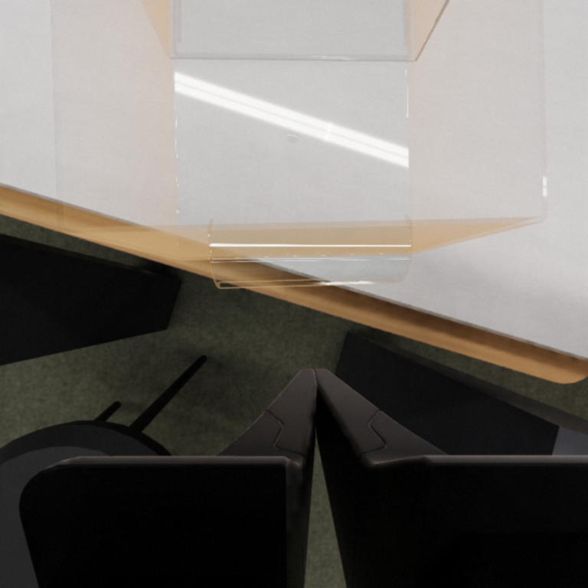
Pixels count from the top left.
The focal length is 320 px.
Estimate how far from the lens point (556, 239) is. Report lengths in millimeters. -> ~201 mm.
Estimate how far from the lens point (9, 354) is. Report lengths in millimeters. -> ~371 mm.
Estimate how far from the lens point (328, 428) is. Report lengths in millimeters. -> ~79 mm.
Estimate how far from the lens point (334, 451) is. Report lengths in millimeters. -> ~74 mm.
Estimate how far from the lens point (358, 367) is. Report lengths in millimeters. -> ~670 mm.
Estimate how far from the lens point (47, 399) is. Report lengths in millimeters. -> ~860 mm.
